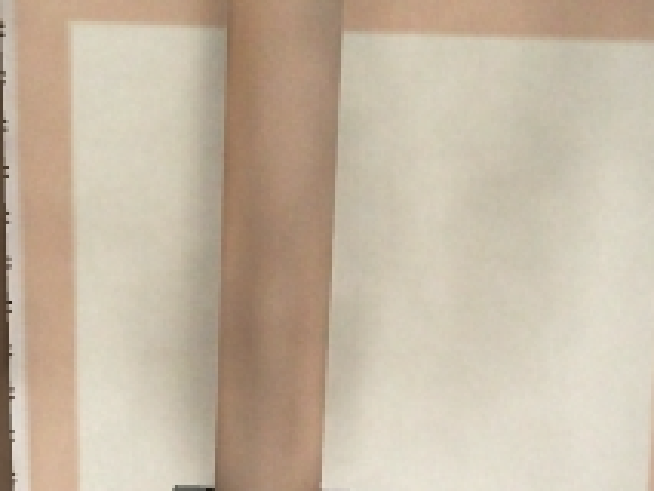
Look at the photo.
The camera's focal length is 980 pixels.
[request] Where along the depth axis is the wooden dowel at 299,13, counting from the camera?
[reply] The depth is 0.135 m.
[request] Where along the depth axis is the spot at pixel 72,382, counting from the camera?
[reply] The depth is 0.186 m.
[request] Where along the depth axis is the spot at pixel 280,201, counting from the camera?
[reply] The depth is 0.137 m.
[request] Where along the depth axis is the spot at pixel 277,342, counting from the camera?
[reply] The depth is 0.139 m.
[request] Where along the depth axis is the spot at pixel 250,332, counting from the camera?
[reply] The depth is 0.139 m.
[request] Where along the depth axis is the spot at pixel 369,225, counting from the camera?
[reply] The depth is 0.186 m.
